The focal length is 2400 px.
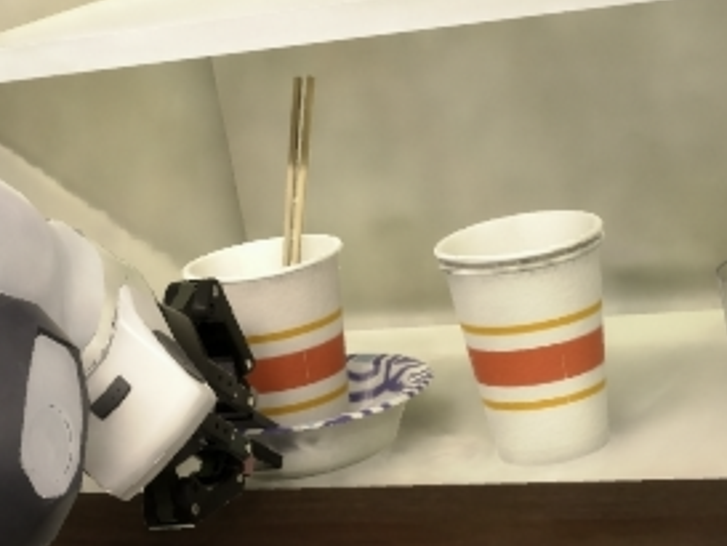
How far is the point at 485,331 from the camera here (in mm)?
1219

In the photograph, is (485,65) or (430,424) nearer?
(430,424)

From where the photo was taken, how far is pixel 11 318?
994 millimetres

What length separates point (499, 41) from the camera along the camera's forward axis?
1.488m

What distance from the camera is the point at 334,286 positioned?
4.250ft

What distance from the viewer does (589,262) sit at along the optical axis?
1216mm

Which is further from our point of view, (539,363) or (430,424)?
(430,424)

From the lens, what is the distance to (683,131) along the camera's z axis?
1.450 m

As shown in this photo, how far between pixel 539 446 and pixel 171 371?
243 millimetres

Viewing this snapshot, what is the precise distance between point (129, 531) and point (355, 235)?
31.9 centimetres

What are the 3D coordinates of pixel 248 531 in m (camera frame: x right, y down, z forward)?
(-0.062, 0.139, 1.294)

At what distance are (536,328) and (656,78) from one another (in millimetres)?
294

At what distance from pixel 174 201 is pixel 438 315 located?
187 mm

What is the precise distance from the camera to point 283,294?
4.170 ft

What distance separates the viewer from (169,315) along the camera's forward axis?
1146 millimetres

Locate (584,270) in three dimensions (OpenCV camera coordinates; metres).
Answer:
(0.112, -0.001, 1.213)
